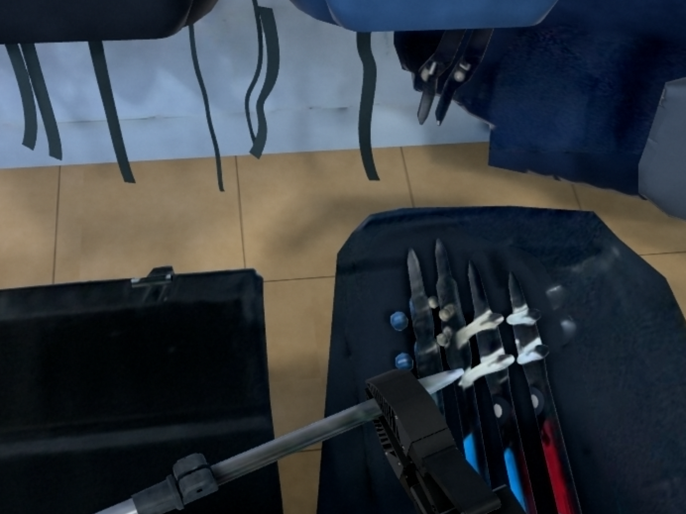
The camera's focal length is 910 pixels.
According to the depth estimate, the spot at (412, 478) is 60.9 cm from the camera.
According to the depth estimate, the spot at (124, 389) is 80.4 cm from the camera.
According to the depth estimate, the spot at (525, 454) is 88.9 cm from the camera.
